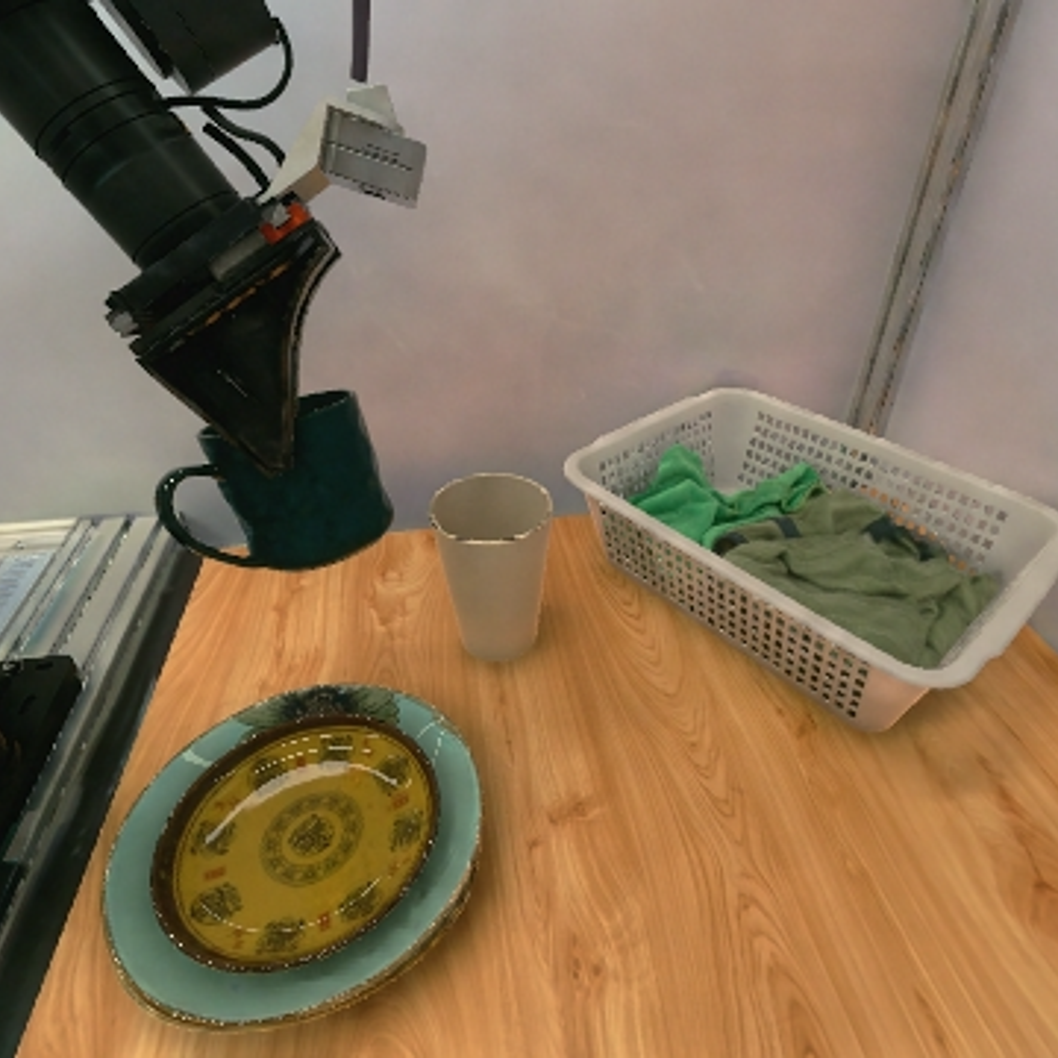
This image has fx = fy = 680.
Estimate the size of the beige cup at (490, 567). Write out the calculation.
Real size ~ 14.4 cm
Edge pixels: (490, 473), (490, 661)
Size in pixels = 661 - 473 = 188 px
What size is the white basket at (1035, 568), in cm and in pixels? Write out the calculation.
Real size ~ 35.8 cm
Edge pixels: (646, 414), (1003, 652)
Size in pixels = sqrt((1003 - 646)**2 + (652 - 414)**2) = 429 px
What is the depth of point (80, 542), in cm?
64.5
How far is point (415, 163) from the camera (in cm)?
30.2
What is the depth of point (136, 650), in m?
0.548
